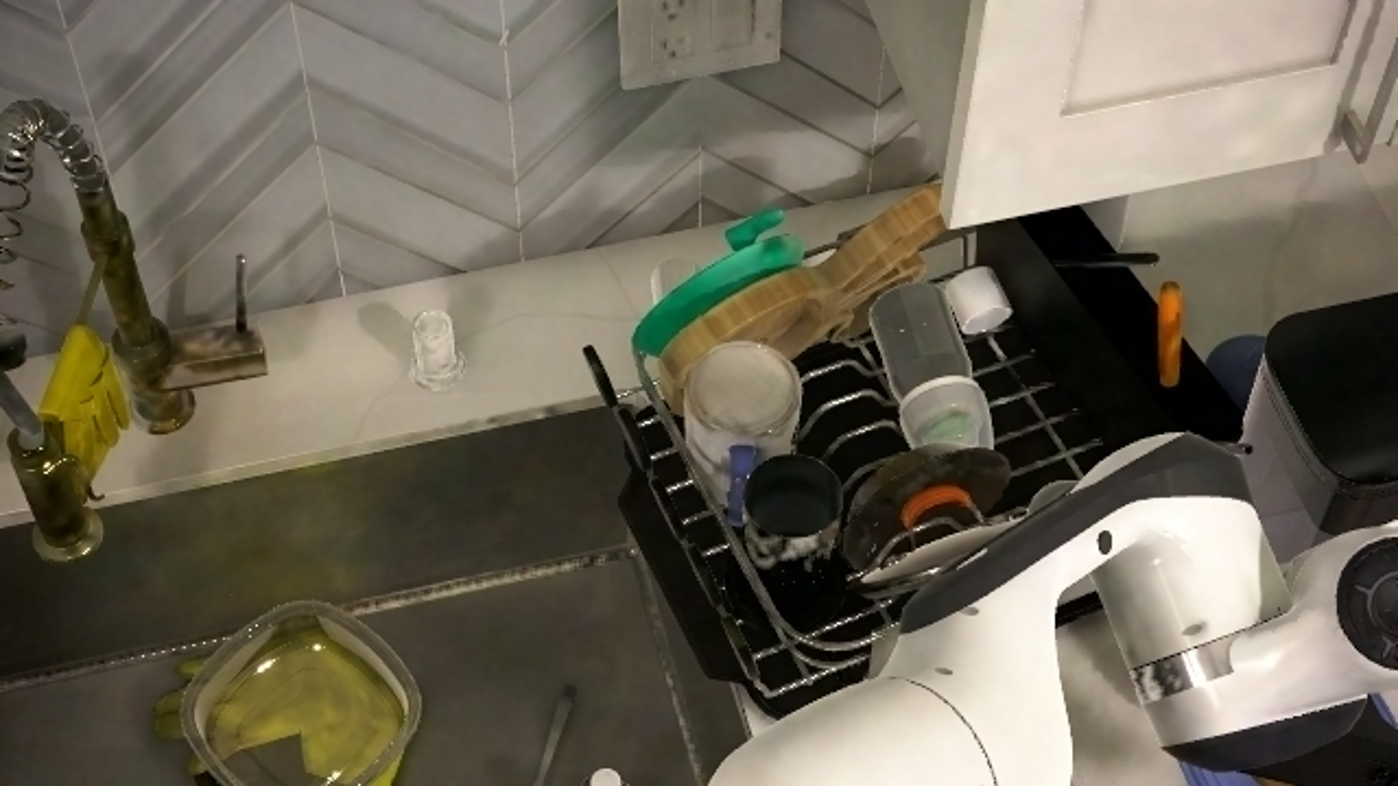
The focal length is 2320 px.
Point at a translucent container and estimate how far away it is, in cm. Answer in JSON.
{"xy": [933, 415], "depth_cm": 166.3}
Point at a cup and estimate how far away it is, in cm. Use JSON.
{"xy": [791, 520], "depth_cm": 164.8}
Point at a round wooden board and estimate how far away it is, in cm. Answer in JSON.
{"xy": [715, 300], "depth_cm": 161.2}
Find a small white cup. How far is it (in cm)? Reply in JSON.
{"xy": [973, 300], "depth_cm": 175.3}
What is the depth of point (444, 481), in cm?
186.0
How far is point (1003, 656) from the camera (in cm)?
108.9
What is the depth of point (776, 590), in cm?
161.8
